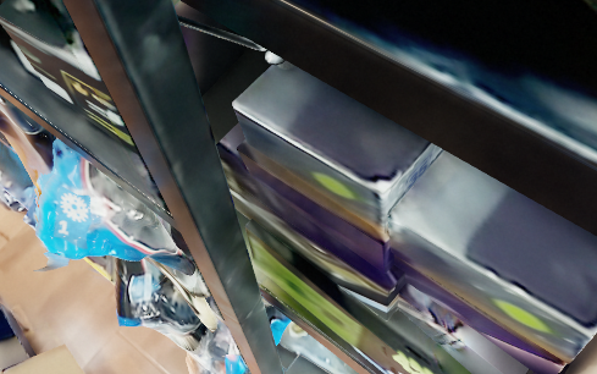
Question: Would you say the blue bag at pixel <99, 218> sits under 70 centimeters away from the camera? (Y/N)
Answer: Y.

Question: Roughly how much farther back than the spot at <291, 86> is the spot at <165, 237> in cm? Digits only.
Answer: 25.3

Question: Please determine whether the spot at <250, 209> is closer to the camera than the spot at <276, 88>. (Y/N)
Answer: N.

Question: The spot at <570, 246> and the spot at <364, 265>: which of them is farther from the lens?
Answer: spot at <364, 265>

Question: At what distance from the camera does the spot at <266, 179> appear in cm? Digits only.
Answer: 33.7

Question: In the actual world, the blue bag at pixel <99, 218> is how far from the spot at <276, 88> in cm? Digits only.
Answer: 31.2

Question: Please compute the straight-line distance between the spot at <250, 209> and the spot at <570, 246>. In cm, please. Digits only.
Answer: 19.3

